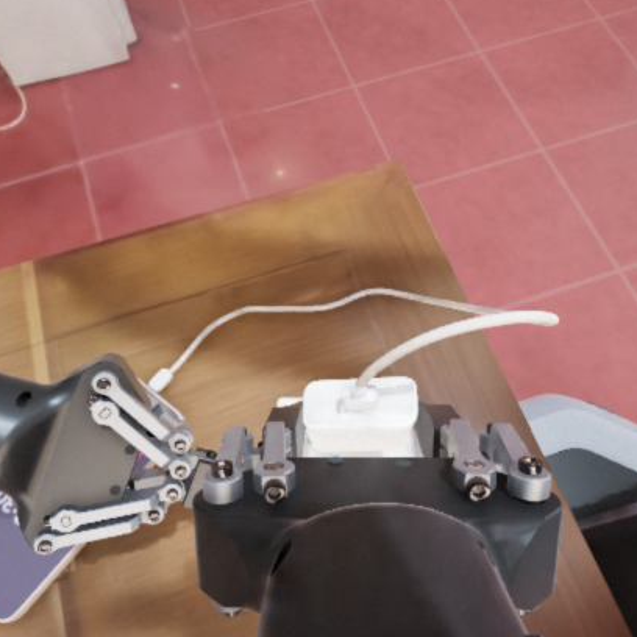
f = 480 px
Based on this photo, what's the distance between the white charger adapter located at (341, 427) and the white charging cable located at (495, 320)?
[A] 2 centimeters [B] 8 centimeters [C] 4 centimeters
B
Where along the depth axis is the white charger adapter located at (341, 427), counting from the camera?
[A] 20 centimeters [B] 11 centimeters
A
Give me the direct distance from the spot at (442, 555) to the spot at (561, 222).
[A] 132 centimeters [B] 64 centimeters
A
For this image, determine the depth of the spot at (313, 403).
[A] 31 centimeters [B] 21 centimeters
B
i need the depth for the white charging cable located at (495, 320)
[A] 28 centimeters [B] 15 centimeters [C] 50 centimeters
B
